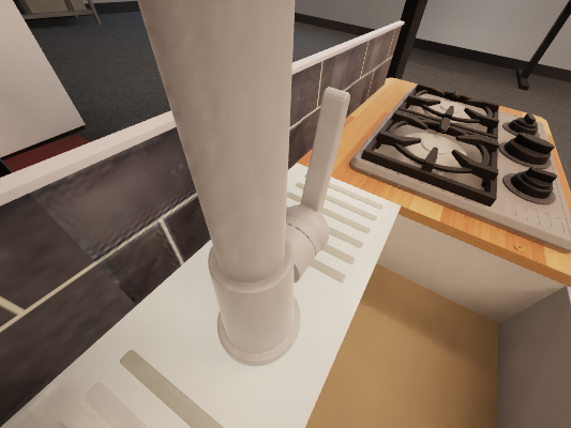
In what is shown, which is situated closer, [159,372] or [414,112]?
[159,372]

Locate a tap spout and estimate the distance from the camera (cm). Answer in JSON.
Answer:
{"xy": [241, 90], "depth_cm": 4.5}

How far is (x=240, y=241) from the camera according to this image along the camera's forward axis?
75mm

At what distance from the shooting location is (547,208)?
21.6 cm

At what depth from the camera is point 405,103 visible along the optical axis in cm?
35.0

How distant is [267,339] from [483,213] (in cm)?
22.2

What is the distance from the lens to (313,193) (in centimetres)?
13.6

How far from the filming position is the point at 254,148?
5.4cm

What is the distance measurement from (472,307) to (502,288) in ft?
0.156

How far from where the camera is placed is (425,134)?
0.968 feet

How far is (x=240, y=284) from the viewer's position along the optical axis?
0.093 meters

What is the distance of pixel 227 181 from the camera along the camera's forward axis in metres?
0.059

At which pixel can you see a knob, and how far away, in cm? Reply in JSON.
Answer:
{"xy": [520, 150], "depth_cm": 26.7}

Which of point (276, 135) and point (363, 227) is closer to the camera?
point (276, 135)

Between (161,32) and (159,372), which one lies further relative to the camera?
(159,372)

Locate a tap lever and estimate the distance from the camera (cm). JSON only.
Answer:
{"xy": [336, 100], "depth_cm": 10.6}

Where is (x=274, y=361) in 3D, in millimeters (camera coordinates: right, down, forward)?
(-5, 82, 139)

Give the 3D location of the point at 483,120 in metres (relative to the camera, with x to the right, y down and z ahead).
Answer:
(0.267, -0.126, 0.311)
